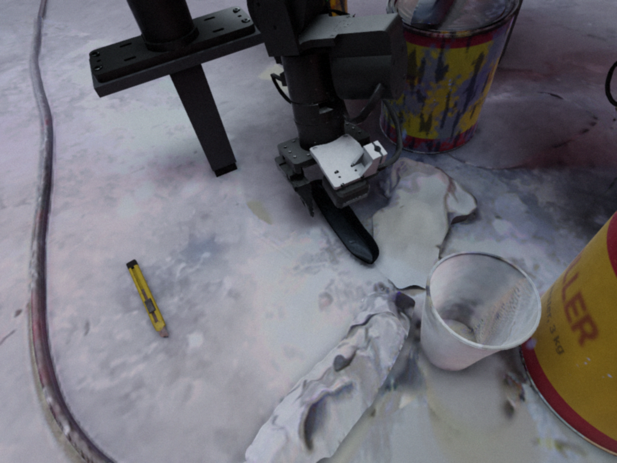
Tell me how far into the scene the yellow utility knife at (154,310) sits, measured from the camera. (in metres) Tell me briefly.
The depth is 0.451 meters.
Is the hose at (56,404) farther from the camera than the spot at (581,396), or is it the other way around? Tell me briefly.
The hose at (56,404) is the farther one.
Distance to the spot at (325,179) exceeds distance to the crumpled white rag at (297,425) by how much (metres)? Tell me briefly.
0.065 meters more distance.
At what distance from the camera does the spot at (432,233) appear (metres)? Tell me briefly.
About 0.466 meters from the camera.
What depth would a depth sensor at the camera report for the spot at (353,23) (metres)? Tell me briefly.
0.327 meters.
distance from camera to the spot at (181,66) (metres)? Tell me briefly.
I'd say 0.426 meters.
